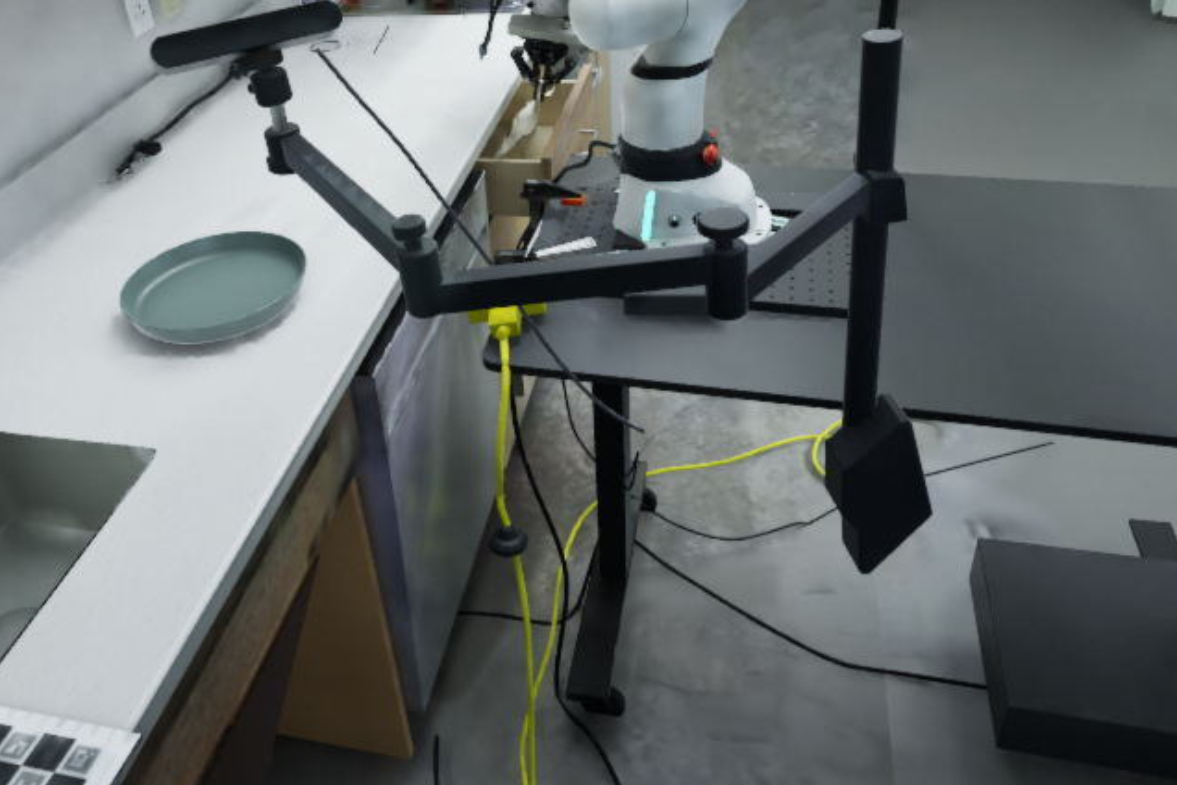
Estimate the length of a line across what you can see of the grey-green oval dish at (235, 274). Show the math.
True size ≈ 25.0 cm
Opposite edges: (122, 311), (306, 265)
Size in pixels = √((306 - 122)² + (311 - 265)²) = 190 px
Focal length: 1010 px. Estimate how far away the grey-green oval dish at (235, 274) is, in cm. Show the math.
Depth = focal length × true size / size in pixels = 1010 × 25.0 / 190 = 132.9 cm
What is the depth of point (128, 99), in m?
1.800
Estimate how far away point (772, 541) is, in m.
2.038
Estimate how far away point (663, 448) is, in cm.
230.1
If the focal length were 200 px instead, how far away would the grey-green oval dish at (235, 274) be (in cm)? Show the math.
Depth = focal length × true size / size in pixels = 200 × 25.0 / 190 = 26.3 cm
